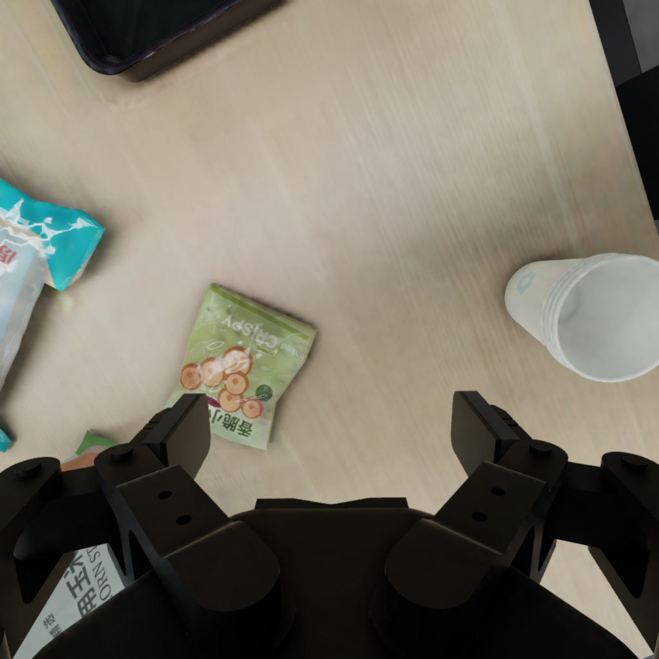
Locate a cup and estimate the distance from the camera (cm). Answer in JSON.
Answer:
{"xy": [604, 297], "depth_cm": 29.2}

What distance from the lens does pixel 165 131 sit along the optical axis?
31.1 cm

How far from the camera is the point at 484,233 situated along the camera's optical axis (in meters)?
0.326

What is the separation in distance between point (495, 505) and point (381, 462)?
31.2 cm

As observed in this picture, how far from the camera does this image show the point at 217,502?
0.384m

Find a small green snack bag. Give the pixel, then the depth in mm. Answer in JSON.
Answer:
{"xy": [246, 336], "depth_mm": 322}

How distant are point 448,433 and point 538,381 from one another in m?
0.087

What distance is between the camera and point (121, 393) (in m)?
0.360

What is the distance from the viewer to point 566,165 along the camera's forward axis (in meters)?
0.314

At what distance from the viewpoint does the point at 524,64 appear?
0.978 ft

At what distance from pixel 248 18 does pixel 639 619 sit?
14.25 inches

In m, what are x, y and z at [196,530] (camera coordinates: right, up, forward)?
(-0.022, -0.033, 0.068)

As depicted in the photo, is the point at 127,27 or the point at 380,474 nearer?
the point at 127,27

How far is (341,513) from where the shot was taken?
0.081 meters

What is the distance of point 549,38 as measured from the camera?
294 millimetres

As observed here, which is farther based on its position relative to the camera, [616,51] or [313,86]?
[616,51]

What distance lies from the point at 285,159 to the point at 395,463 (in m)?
0.269

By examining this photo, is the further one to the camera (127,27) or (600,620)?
(600,620)

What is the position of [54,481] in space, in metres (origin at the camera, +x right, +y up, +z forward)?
(-0.062, -0.034, 0.094)
